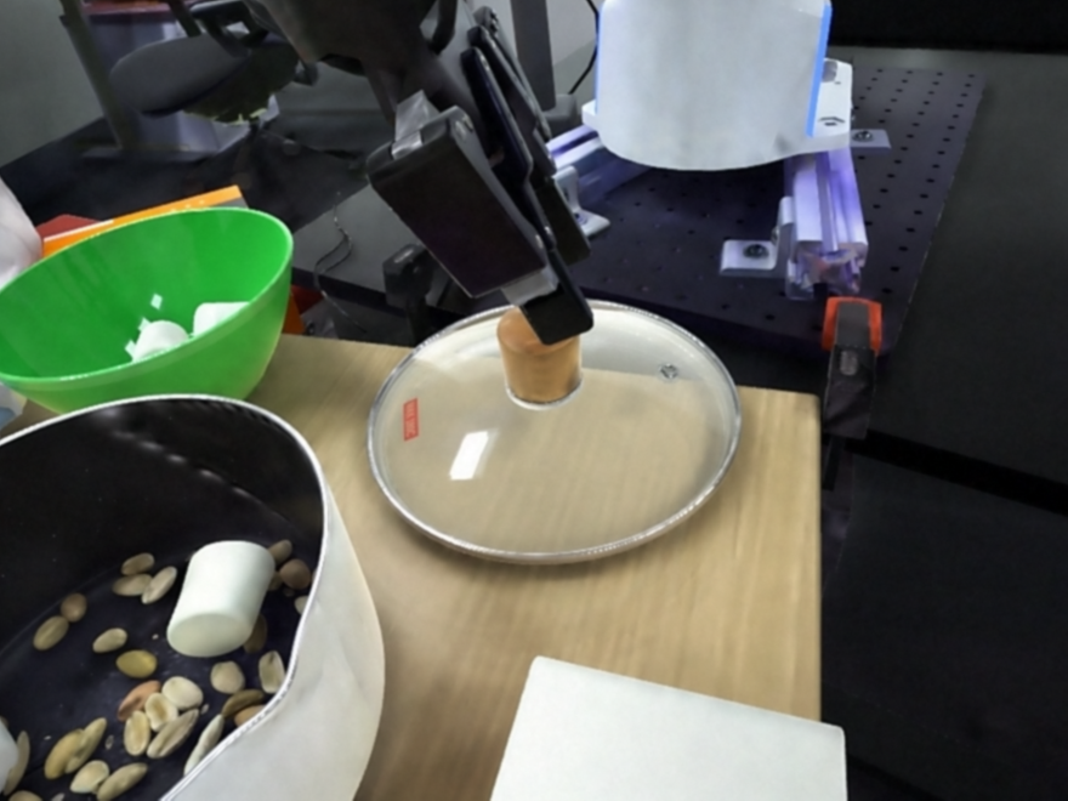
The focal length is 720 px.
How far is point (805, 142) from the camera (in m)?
0.45
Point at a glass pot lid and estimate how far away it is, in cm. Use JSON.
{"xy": [574, 472], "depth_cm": 28.5}
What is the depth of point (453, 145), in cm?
18.5
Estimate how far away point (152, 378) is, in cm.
31.4
